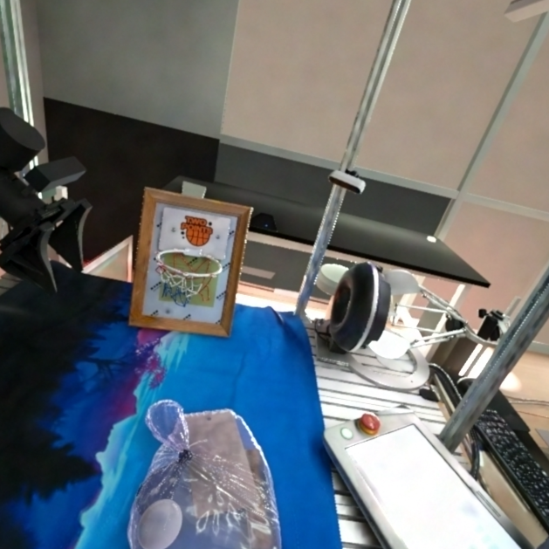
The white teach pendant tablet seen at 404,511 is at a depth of 21.7 inches.
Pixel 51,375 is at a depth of 26.5 inches.
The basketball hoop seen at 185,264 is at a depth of 33.3 inches.
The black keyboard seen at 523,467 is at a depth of 28.8 inches.
